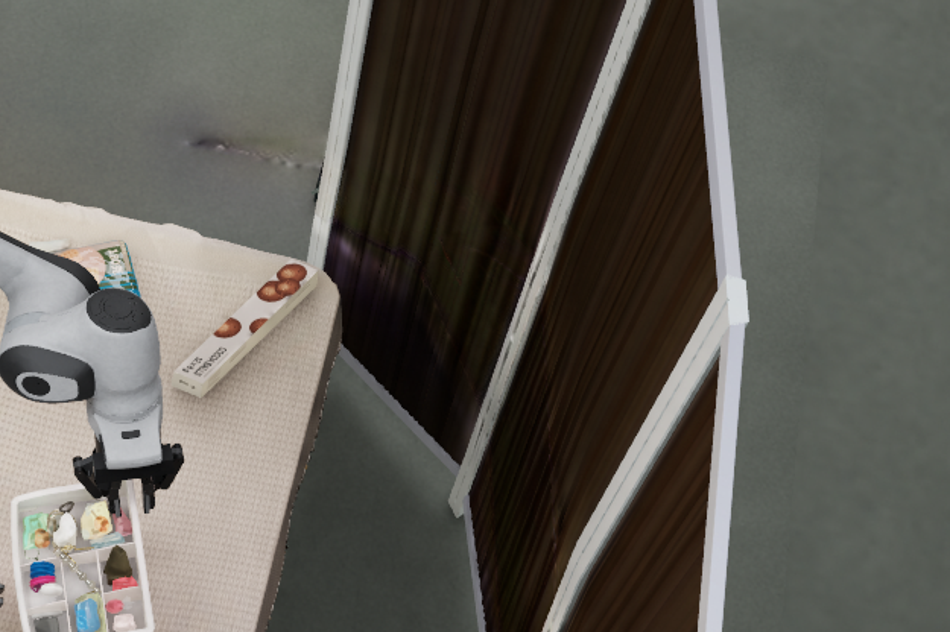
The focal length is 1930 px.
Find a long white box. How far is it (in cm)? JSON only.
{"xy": [257, 327], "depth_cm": 272.7}
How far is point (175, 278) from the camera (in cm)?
280.1
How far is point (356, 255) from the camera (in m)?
3.206
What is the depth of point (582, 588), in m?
2.308
